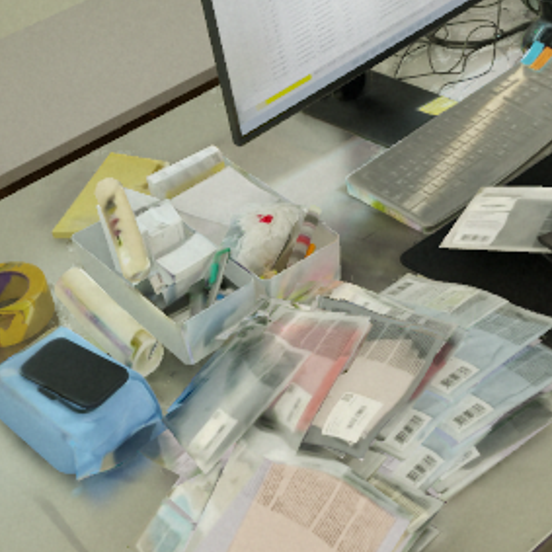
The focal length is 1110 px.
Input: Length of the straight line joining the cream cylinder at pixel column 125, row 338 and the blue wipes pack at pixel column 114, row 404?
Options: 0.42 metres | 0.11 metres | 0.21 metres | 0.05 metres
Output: 0.11 metres
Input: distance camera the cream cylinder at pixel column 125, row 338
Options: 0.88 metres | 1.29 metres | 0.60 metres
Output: 1.29 metres
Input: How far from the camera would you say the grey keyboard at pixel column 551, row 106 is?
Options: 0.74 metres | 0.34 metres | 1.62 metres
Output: 1.62 metres
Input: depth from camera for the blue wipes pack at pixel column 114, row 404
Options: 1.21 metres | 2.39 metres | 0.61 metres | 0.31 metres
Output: 1.21 metres
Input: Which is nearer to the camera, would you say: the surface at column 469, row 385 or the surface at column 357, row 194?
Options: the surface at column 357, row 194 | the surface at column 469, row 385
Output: the surface at column 469, row 385
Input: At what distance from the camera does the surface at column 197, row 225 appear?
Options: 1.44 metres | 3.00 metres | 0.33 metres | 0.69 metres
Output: 1.44 metres
